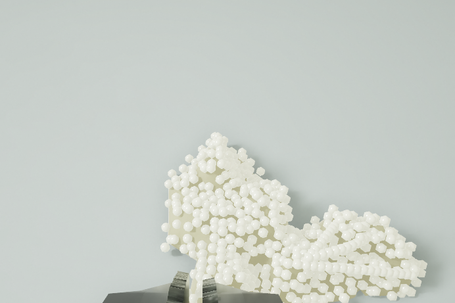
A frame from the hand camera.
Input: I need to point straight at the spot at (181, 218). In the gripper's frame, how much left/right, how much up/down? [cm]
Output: Left: 0.4cm / up: 1.7cm.
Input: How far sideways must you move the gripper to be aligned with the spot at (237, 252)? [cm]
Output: Right: 1.1cm.
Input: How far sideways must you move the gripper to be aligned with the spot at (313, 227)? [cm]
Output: Right: 3.3cm.
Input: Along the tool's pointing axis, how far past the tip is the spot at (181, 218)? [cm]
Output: Approx. 1.4cm.
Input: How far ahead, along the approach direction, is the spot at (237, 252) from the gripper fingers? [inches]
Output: Approx. 0.3in.
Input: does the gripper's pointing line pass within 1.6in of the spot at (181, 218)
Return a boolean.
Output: True
